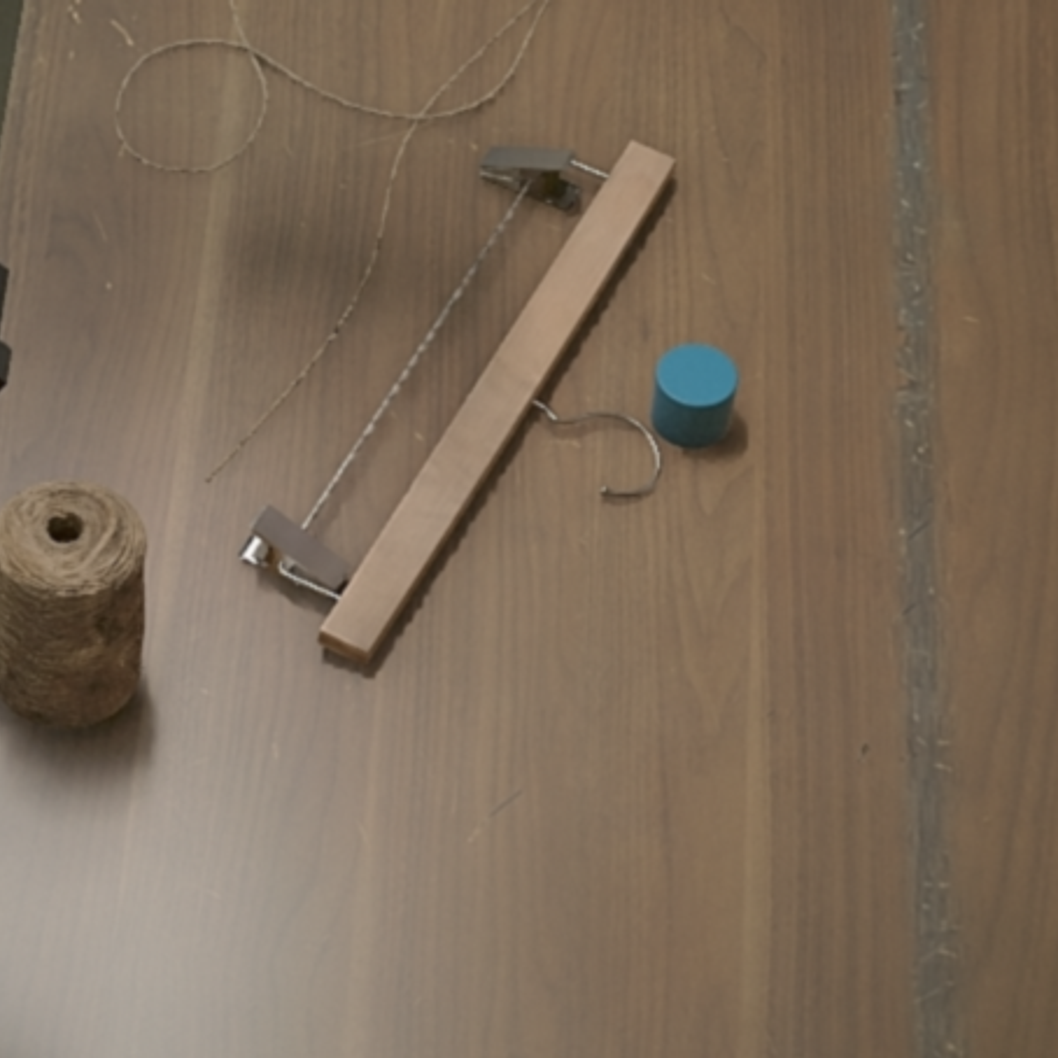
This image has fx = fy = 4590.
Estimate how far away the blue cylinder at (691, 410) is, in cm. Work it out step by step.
Real size ≈ 5.0 cm
Edges: (685, 447), (702, 345)
Size in pixels = √((702 - 685)² + (447 - 345)²) = 103 px
Depth = focal length · real size / size in pixels = 4590 · 5.0 / 103 = 222.8 cm
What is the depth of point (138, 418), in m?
2.226
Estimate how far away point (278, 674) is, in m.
2.137
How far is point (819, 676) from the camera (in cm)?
216.1
